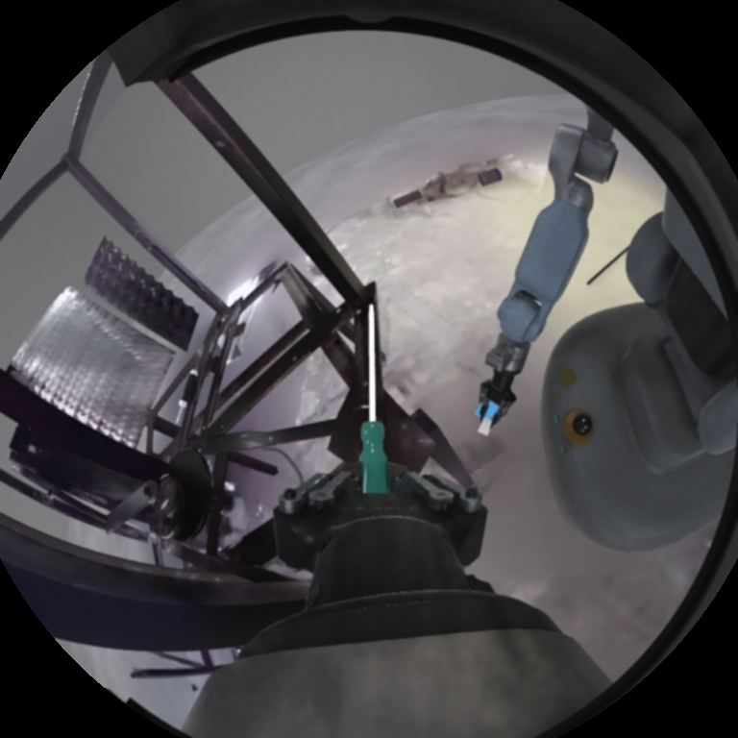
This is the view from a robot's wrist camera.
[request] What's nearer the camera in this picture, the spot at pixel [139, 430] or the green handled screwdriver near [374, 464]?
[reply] green handled screwdriver near [374, 464]
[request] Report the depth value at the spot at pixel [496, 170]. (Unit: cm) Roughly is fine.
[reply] 125
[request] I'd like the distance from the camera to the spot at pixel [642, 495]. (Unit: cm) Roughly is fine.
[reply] 30
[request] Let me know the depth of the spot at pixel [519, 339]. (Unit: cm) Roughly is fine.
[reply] 50
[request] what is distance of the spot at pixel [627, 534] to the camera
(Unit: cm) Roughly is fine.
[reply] 29
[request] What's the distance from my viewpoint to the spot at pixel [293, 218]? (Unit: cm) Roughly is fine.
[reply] 26
